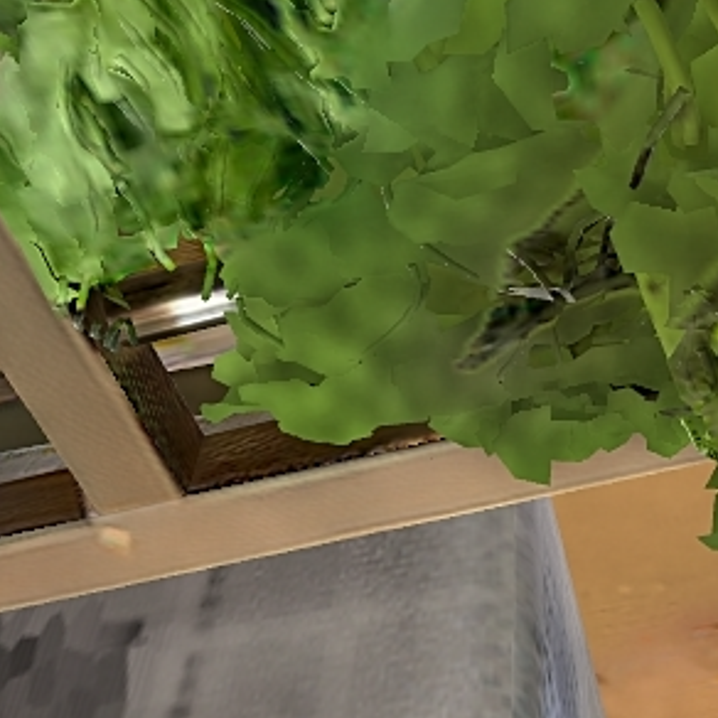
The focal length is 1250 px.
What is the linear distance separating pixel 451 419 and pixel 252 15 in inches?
4.55

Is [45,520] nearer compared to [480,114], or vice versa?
[480,114]

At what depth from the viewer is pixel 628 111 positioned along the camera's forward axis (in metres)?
0.201

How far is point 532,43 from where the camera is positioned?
0.195 metres

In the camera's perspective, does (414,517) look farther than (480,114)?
Yes

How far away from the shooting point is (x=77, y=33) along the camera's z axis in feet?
0.779

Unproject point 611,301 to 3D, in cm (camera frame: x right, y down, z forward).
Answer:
(5.9, -1.3, 28.6)

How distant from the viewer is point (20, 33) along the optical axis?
24.2 centimetres

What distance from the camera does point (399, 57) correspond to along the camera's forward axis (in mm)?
205

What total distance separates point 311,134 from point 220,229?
40 mm

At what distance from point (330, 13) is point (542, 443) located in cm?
12.2

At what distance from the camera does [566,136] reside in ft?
0.726

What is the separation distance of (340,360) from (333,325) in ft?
0.035

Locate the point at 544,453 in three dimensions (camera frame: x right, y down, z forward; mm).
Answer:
(45, 23, 298)

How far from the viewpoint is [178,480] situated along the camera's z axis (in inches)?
13.01

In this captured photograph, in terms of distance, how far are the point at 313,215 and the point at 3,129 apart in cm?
6.6

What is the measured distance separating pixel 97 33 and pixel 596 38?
0.096 metres

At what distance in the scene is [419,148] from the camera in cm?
24.0

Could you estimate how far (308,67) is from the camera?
0.225m

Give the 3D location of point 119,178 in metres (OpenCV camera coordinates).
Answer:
(-0.048, -0.036, 0.260)
